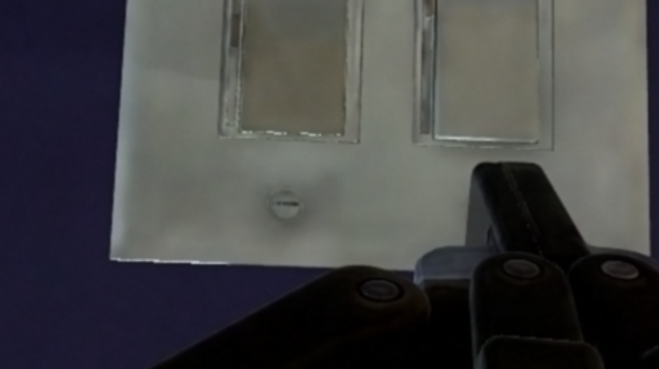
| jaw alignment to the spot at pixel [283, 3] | Left by 0.04 metres, up by 0.02 metres |
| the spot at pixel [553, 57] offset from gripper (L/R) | Right by 0.03 metres |
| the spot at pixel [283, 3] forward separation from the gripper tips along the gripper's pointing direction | 0.08 metres |
